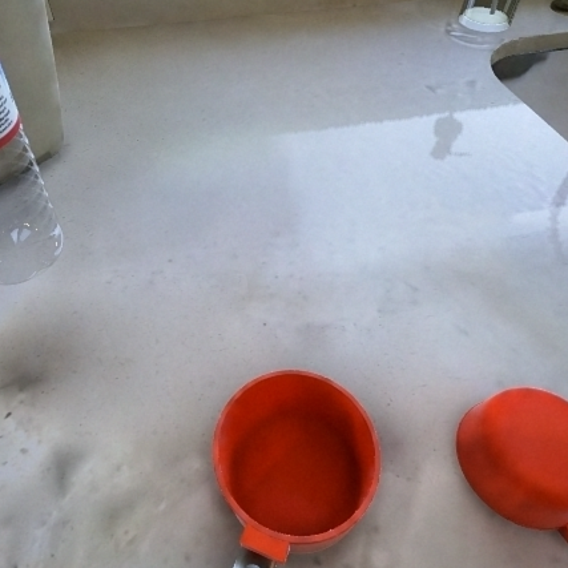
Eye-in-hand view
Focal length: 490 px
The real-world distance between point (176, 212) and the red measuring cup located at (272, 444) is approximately 0.191 m.
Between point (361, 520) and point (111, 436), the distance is 0.130 m.
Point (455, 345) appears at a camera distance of 0.300 m.
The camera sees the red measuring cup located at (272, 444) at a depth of 0.249 m.
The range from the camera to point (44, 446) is 0.245 m.
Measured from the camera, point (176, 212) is 0.362 m away.
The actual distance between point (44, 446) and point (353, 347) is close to 0.176 m.
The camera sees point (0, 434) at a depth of 0.247 m.
